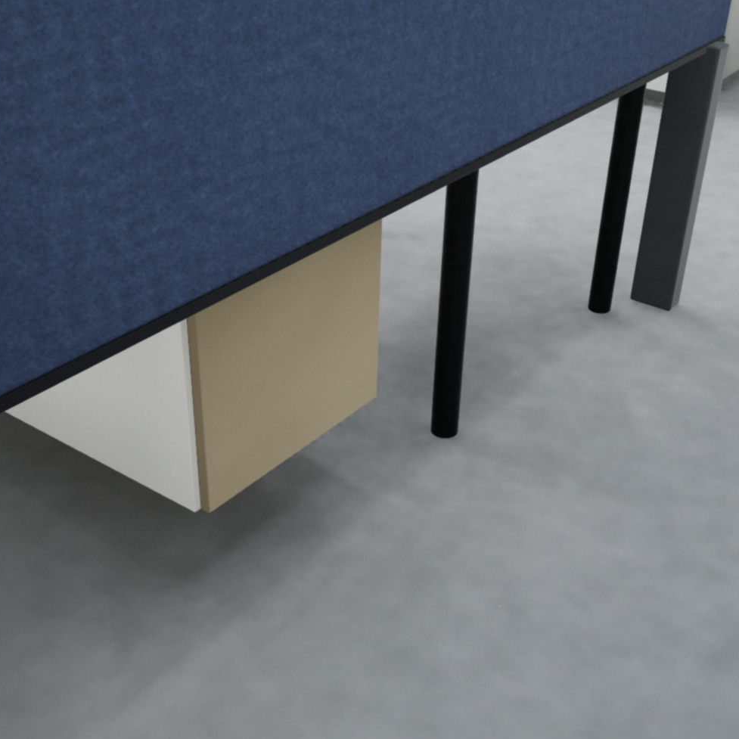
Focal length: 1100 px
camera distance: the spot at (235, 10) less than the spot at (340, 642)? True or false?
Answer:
True
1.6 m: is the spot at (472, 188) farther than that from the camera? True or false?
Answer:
False
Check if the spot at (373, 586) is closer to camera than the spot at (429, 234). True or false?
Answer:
True
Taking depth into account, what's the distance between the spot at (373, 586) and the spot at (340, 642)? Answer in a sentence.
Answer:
The spot at (340, 642) lies at a distance from the spot at (373, 586) of about 0.091 m.
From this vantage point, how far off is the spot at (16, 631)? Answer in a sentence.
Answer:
The spot at (16, 631) appears at a camera distance of 1.110 m.
